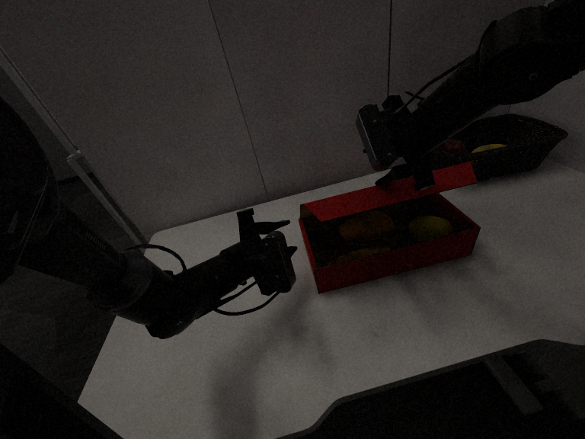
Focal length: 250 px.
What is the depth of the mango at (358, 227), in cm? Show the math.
Real size: about 11.9 cm
Edge pixels: (339, 231), (392, 222)
Size in the image = sqrt((392 - 339)^2 + (231 - 222)^2) = 54 px
Distance = focal length * real size / size in the image = 250 * 11.9 / 54 = 55.1 cm
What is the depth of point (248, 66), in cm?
61.3
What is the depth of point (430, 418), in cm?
89.2
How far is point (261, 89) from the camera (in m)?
0.645
